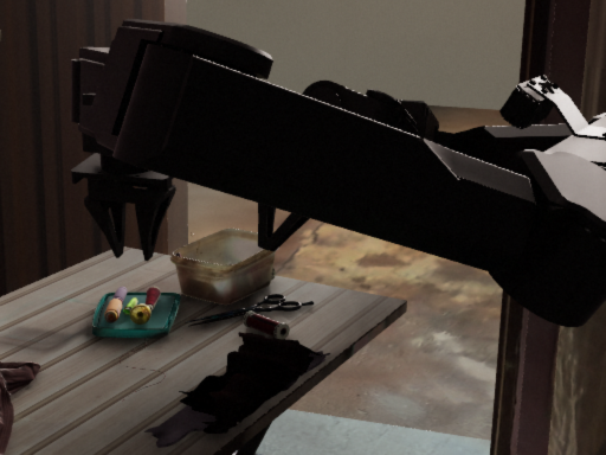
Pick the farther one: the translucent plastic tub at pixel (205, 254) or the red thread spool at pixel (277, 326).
The translucent plastic tub, I'd say.
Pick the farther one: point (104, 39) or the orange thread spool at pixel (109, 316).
Point (104, 39), I'd say.
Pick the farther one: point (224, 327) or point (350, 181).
Point (224, 327), I'd say.
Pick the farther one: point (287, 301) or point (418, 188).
Point (287, 301), I'd say.
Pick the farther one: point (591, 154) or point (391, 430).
Point (391, 430), I'd say.
